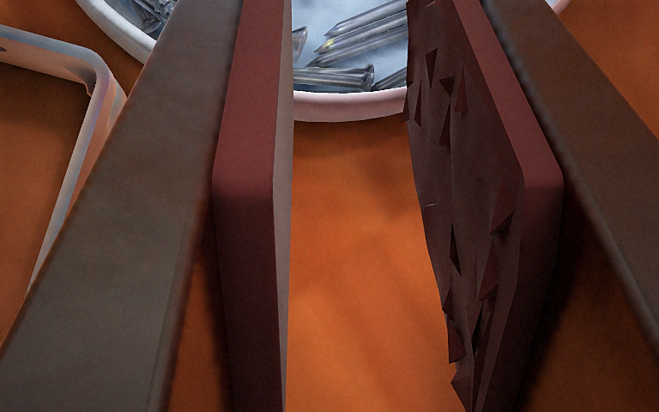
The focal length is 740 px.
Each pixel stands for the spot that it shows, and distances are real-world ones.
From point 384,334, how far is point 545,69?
0.078 metres

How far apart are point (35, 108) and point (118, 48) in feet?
0.051

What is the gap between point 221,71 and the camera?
0.044 metres

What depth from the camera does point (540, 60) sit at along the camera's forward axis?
0.149 ft

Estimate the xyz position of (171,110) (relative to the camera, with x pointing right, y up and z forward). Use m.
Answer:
(-0.009, 0.005, 0.040)

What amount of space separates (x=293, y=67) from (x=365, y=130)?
0.015 metres

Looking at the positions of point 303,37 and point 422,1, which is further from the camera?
point 303,37

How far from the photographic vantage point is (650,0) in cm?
12.8

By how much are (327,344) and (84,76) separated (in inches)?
2.12

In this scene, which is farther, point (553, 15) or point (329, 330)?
point (329, 330)

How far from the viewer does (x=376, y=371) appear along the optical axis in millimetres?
117

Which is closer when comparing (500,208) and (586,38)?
(500,208)

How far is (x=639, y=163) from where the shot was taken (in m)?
0.036

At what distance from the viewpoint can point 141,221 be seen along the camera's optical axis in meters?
0.032

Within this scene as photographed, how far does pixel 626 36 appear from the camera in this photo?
12.7 cm

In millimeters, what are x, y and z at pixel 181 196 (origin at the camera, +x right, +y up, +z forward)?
(-7, 0, 34)

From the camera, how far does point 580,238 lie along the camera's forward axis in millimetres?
34
